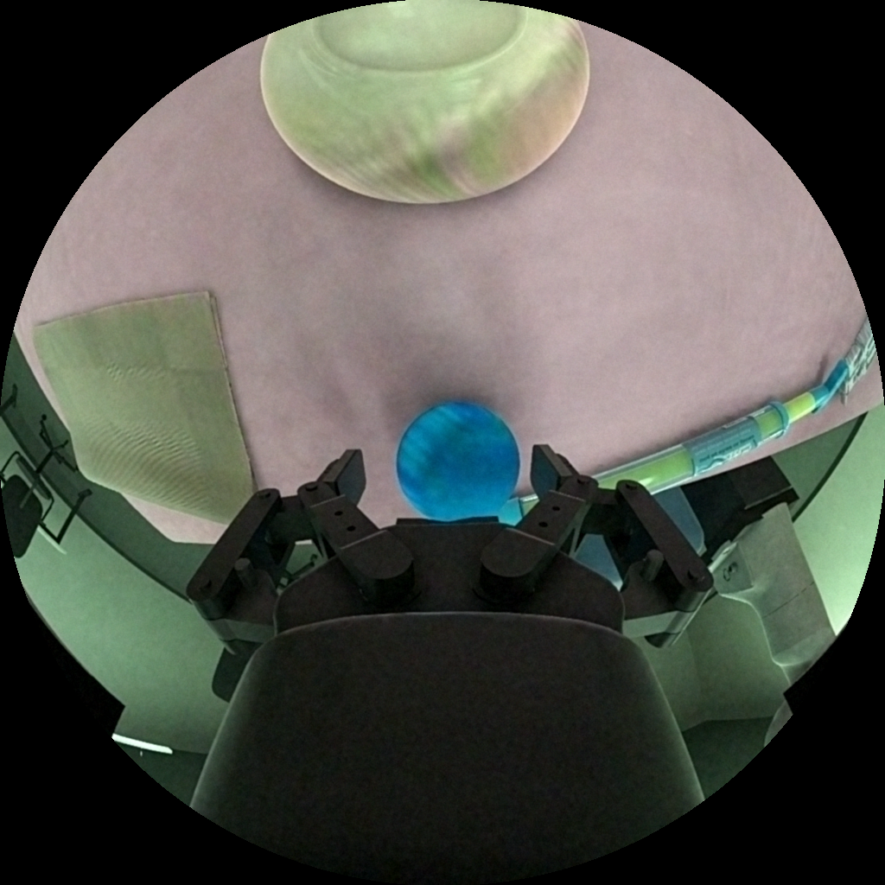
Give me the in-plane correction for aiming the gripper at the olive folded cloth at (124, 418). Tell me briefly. Correction is 11.1 inches left and 1.0 inches up.
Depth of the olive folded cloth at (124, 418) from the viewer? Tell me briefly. The depth is 6.4 inches.
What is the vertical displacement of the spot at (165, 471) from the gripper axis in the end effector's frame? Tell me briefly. Jog 1.2 inches down.
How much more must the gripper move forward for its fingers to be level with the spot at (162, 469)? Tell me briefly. Around 1.2 inches to go.
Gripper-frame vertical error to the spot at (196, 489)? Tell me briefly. It's 1.9 inches down.
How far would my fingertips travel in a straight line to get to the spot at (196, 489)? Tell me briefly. About 9.0 inches from the spot at (196, 489).
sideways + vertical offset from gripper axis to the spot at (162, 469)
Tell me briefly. 10.2 inches left and 1.2 inches down should do it.
